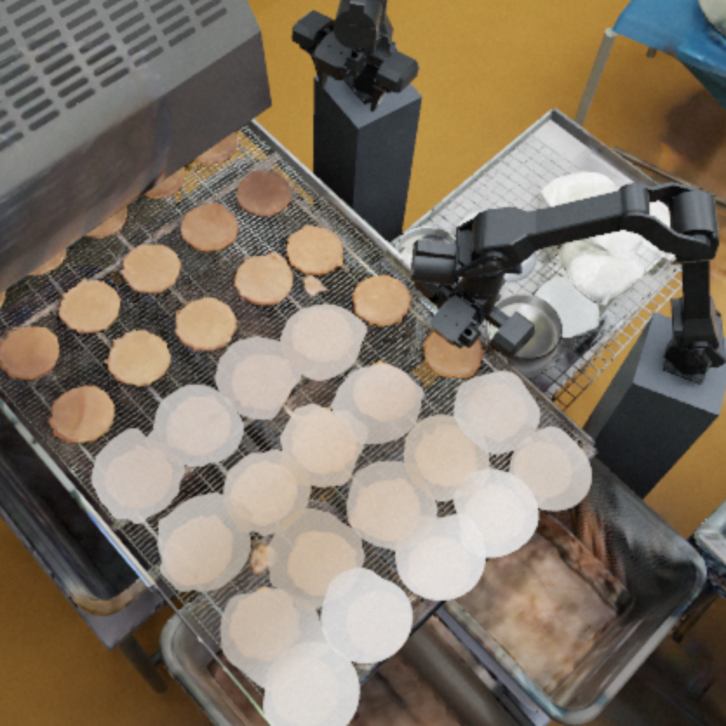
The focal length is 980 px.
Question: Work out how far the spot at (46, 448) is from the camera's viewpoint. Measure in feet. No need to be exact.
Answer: Approximately 6 feet

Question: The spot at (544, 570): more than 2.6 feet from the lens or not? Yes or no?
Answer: Yes

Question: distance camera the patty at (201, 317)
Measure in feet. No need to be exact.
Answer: Approximately 5 feet

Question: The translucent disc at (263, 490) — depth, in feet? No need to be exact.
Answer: Approximately 5 feet

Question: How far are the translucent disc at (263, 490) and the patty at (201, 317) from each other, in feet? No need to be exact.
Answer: Approximately 1 foot

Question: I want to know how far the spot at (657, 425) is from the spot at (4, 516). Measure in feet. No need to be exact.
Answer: Approximately 4 feet

